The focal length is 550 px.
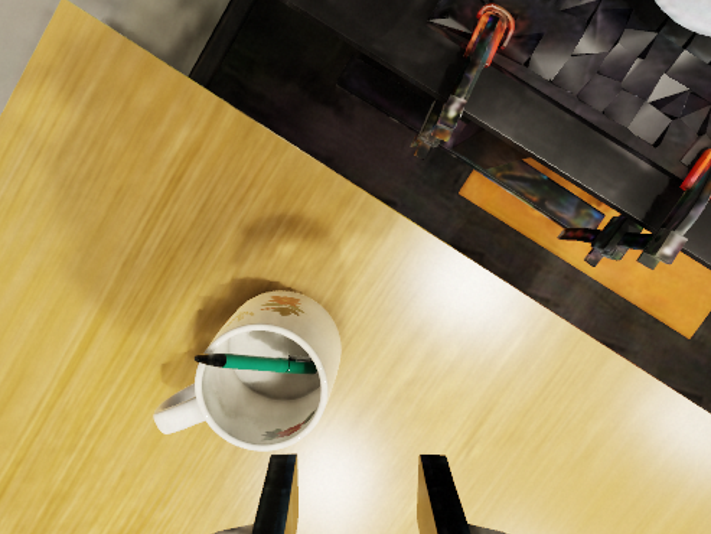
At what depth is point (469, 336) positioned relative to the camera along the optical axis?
46.3 cm

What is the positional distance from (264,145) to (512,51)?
0.709ft

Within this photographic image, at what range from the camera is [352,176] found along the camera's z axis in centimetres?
122.8

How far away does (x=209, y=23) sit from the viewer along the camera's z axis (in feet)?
3.485

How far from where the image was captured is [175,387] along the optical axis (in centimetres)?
47.2

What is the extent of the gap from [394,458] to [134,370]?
237mm

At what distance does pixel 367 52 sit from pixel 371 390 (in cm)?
28.9

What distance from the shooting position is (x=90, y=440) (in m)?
0.480

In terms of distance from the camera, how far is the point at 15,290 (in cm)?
46.3

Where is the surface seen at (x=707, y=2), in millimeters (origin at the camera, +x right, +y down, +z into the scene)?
(243, -183, 389)

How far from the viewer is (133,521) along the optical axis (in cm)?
48.9

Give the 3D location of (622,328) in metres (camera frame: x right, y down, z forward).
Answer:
(0.600, 0.138, 1.258)

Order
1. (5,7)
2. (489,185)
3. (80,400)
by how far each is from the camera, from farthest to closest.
(489,185), (5,7), (80,400)

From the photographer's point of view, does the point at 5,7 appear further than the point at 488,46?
Yes

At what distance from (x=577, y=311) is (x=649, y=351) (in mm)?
188

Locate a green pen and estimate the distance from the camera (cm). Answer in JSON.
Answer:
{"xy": [268, 362], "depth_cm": 39.4}

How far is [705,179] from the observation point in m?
0.444

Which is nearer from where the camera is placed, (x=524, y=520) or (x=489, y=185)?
(x=524, y=520)
